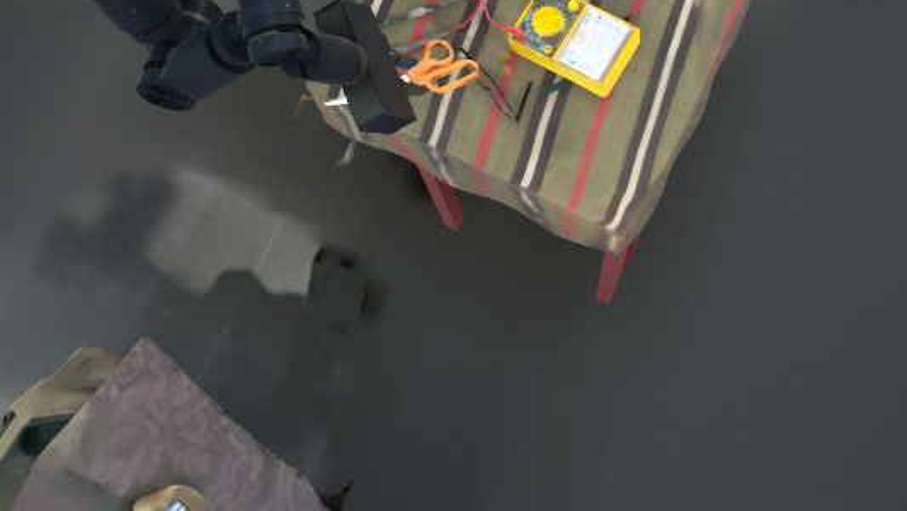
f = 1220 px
the yellow multimeter at pixel [569, 29] size along longest axis	16 cm
3D distance between the orange scissors at pixel [424, 70] and the yellow multimeter at pixel [569, 29]	21 cm
required jaw opening for the yellow multimeter at pixel [569, 29]	11 cm
